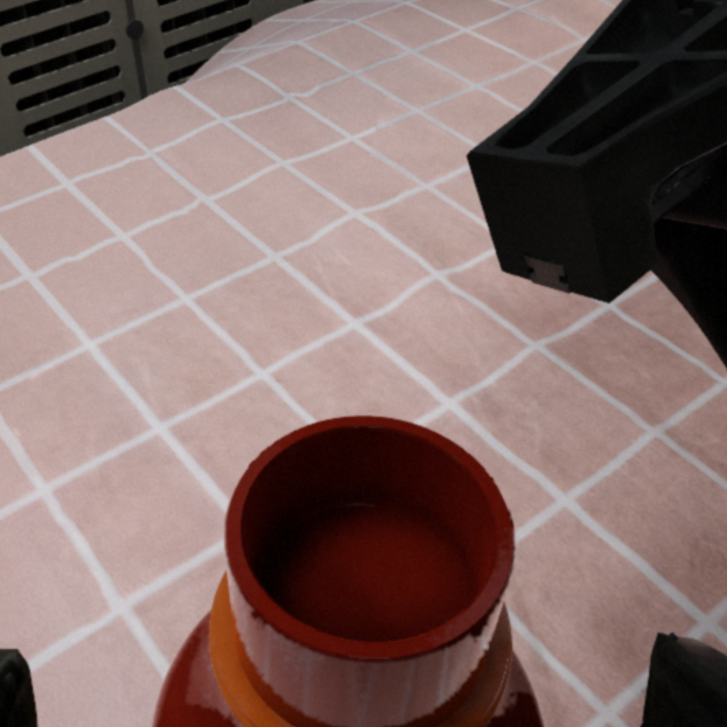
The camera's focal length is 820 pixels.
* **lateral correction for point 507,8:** Right
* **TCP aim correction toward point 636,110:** Right: 4 cm and up: 8 cm
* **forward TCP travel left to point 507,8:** 40 cm
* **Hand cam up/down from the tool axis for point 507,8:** Up
